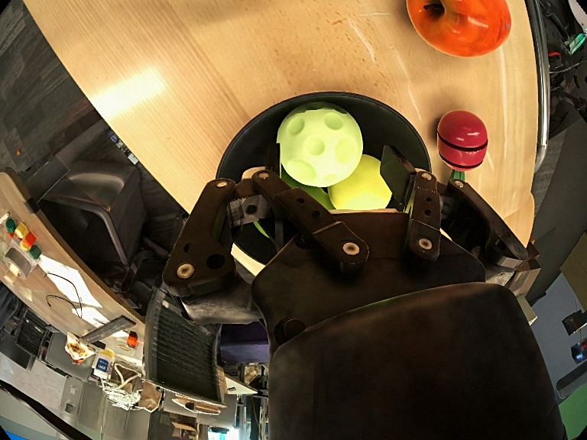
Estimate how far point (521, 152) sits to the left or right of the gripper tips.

28.1 centimeters right

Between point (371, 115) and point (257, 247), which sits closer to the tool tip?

point (371, 115)

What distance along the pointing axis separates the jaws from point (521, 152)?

roughly 6.0 centimeters

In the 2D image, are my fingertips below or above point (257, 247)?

above

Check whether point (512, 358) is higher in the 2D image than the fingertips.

no

